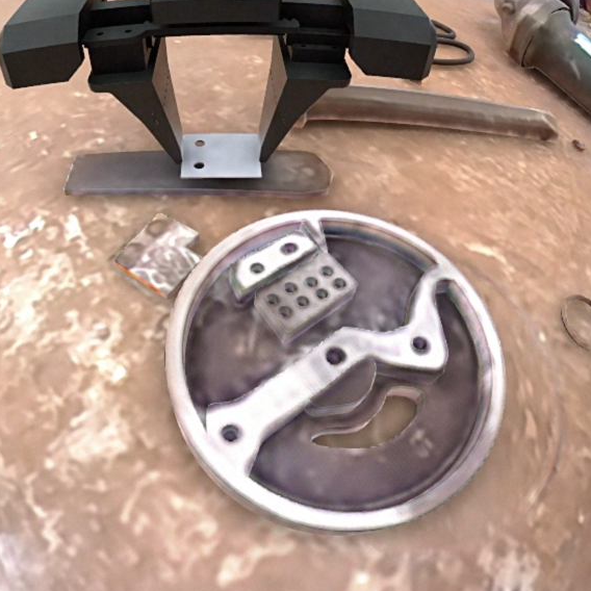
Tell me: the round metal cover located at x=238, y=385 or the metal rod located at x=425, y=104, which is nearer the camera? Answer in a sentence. When the round metal cover located at x=238, y=385 and the metal rod located at x=425, y=104 are compared by distance to the camera, the closer is the round metal cover.
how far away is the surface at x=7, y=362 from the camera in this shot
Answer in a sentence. The camera's distance to the surface at x=7, y=362 comes out to 0.191m.
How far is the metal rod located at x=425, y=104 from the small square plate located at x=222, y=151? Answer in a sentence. A string stretched from the metal rod located at x=425, y=104 to the small square plate located at x=222, y=151 would measure 0.152m.
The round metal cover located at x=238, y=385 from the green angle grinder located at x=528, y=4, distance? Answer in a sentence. The 3D distance between the round metal cover located at x=238, y=385 and the green angle grinder located at x=528, y=4 comes to 0.439m.
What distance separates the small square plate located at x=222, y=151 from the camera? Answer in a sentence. The camera sees the small square plate located at x=222, y=151 at a depth of 0.255m.
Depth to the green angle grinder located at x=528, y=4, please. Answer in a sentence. Relative to the camera, the green angle grinder located at x=528, y=4 sits at a depth of 0.367m.
